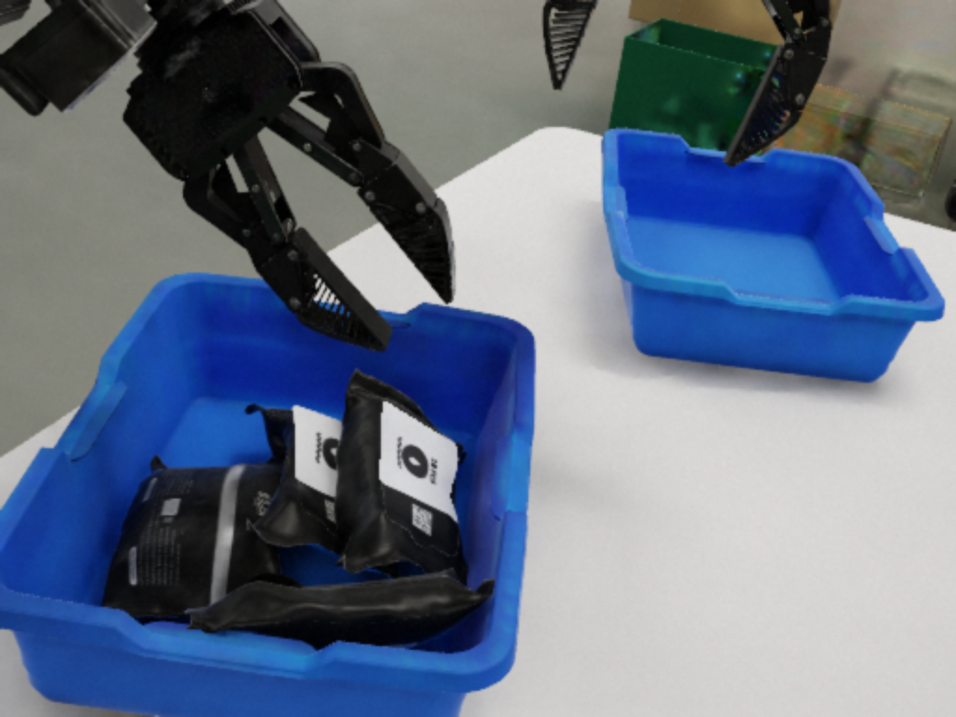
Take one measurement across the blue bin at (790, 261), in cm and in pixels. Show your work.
Actual span ≈ 24.3 cm
Opposite edges: (608, 238), (931, 279)
Span in the image = √((931 − 608)² + (279 − 238)²) = 326 px
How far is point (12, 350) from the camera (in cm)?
225.9
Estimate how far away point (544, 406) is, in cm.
83.3
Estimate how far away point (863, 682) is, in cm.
63.2
